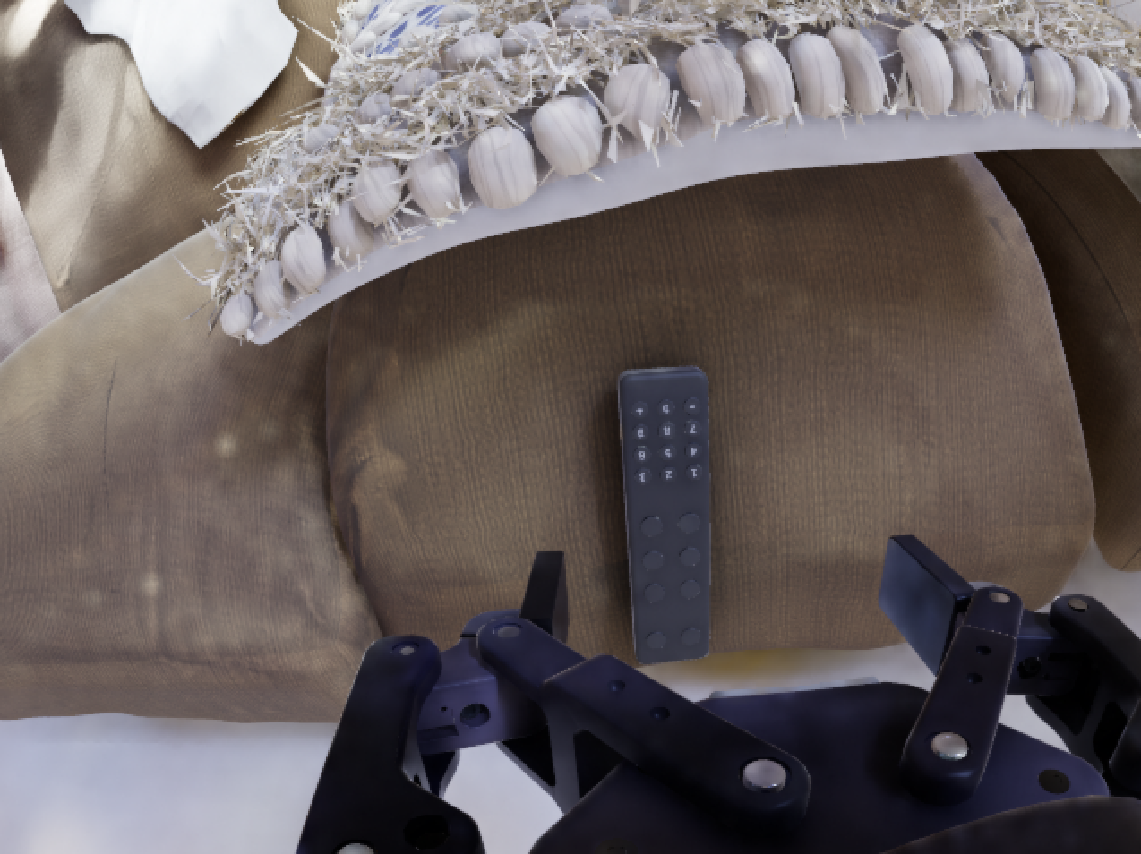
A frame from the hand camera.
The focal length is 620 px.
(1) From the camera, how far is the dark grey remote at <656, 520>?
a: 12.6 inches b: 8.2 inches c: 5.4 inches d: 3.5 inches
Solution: a
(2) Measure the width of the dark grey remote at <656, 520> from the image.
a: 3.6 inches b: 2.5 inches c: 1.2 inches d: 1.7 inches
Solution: d
